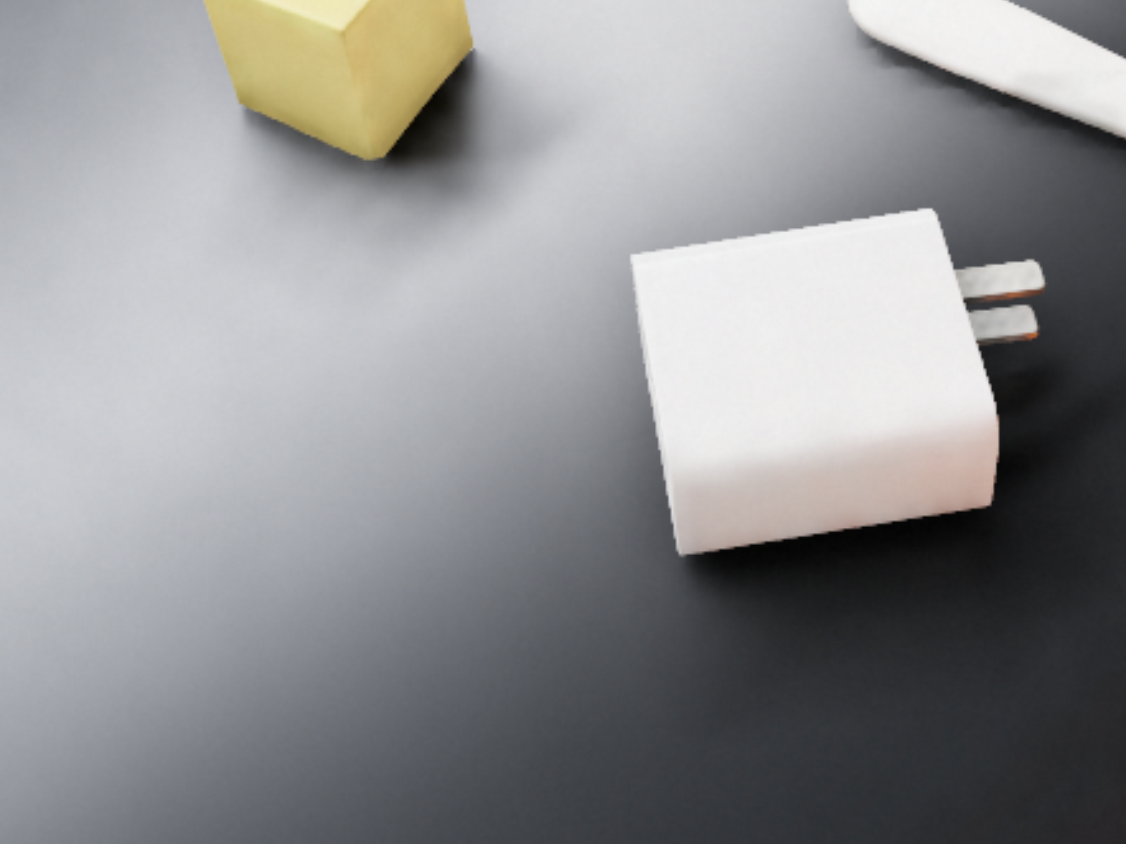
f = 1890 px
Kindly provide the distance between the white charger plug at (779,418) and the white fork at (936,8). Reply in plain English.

Around 11.3 cm, point to point.

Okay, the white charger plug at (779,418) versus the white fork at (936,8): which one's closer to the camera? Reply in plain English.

That's the white charger plug.

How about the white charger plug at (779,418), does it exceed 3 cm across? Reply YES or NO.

YES

